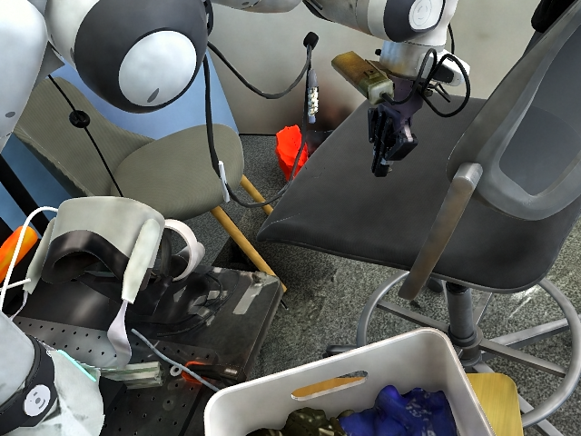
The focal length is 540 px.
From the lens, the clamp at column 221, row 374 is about 28.0 inches away.
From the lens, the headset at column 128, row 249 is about 28.3 inches away.
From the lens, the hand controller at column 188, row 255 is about 33.8 inches away.
